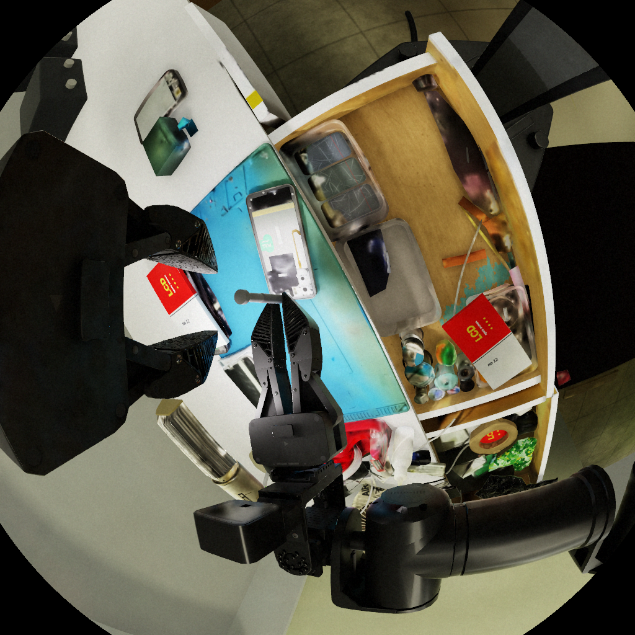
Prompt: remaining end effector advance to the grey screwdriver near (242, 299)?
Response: 1.9 cm.

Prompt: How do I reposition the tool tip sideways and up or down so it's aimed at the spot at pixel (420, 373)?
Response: Right 25.4 cm / down 12.4 cm.

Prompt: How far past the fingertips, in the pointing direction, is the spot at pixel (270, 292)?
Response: 17.5 cm.

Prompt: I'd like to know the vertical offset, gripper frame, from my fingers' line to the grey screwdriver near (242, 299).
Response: Up 0.2 cm.

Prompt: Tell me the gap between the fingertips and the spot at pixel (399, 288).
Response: 30.9 cm.

